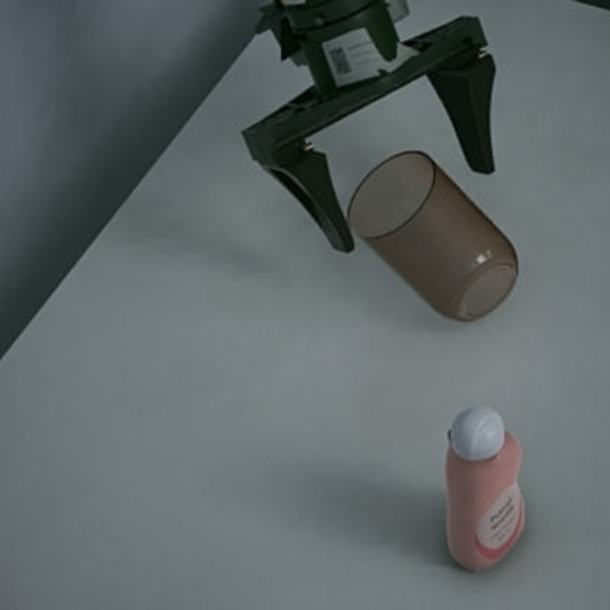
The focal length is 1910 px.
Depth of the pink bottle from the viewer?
98.3 cm
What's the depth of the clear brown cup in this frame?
113.2 cm
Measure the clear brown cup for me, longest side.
11.5 cm
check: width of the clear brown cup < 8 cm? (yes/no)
yes
